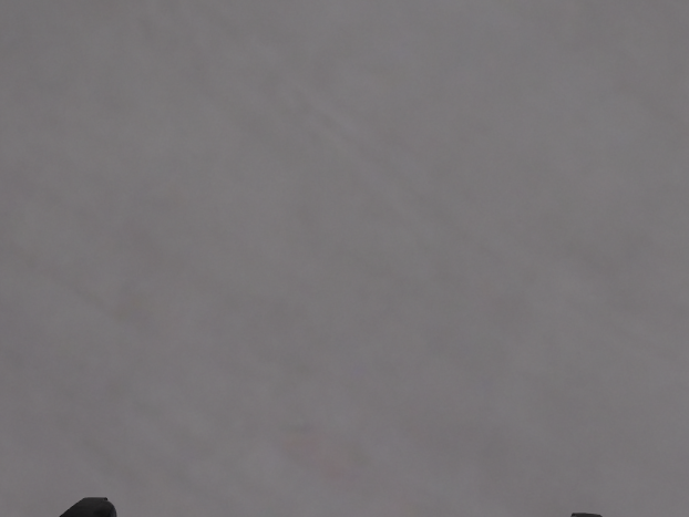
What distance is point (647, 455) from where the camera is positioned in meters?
0.200

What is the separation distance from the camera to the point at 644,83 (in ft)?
0.647

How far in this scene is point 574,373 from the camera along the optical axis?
20.0cm

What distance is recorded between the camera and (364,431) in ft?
0.673

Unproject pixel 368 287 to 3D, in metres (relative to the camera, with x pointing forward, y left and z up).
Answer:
(0.204, -0.006, -0.007)

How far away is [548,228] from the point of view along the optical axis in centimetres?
20.0

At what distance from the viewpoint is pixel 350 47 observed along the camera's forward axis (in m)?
0.203

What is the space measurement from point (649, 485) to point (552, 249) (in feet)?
0.196

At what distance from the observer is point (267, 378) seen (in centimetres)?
20.7

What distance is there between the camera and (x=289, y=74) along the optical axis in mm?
204

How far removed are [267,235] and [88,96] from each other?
5.5 centimetres

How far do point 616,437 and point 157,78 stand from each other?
0.453ft

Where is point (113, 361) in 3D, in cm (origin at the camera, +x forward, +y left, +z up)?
(21.0, 5.7, -2.6)

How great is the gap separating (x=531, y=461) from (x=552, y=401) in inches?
0.60

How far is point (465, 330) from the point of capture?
0.202 meters

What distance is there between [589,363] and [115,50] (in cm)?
13.5

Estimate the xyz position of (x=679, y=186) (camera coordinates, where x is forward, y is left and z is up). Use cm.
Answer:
(19.7, -7.6, 1.6)

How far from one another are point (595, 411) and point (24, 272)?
0.467 feet
